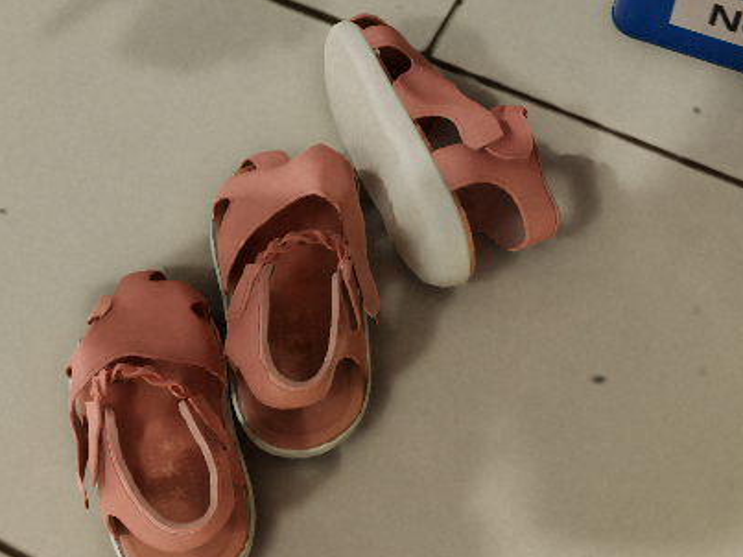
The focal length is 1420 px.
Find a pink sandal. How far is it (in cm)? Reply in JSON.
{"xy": [316, 343], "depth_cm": 61.4}
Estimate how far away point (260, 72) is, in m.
0.716
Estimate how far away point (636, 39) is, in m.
0.727
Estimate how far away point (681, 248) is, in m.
0.660
